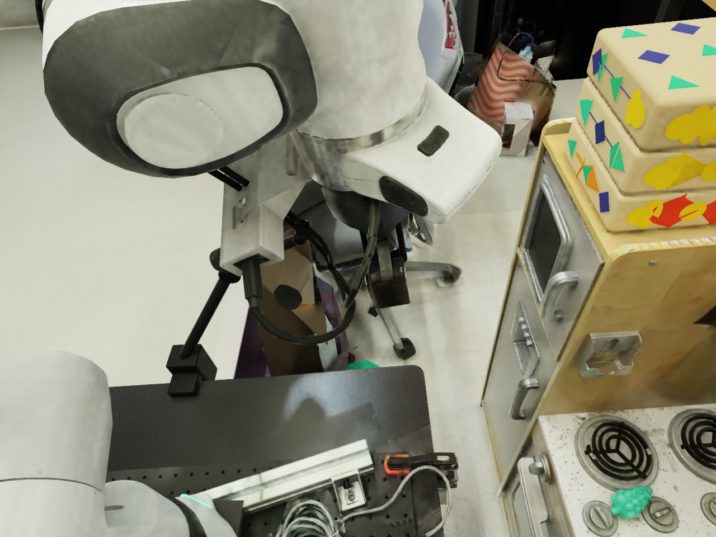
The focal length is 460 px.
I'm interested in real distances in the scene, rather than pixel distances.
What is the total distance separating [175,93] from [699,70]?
53.1 cm

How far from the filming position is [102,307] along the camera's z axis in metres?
1.916

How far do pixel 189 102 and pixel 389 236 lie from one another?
0.188 metres

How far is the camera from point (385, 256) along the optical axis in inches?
13.65

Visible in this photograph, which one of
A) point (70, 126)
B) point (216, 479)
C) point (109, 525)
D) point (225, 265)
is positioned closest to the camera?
point (70, 126)

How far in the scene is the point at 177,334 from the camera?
1.789 metres

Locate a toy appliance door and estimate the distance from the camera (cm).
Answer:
(559, 276), 64.6 cm

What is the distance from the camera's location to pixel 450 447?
1.410 meters

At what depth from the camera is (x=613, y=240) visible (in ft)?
1.868

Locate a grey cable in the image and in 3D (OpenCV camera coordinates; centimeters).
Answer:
[309, 531], at (-6.8, 36.4, 63.8)

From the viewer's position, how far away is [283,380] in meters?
0.826

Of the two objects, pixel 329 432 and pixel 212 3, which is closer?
pixel 212 3

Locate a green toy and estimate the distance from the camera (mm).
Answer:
(624, 504), 736 mm

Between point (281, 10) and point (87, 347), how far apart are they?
1.951 m

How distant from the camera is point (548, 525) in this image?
88.8 centimetres

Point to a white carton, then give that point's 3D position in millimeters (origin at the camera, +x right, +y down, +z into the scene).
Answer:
(509, 136), at (732, -635, 2220)

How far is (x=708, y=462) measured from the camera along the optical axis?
0.795 meters

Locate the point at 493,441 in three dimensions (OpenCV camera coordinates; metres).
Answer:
(0.396, 0.507, 1.350)

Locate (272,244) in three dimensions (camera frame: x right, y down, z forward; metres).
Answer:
(-0.052, -0.015, 0.283)

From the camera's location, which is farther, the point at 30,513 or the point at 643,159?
the point at 643,159

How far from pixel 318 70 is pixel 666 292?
0.580 m
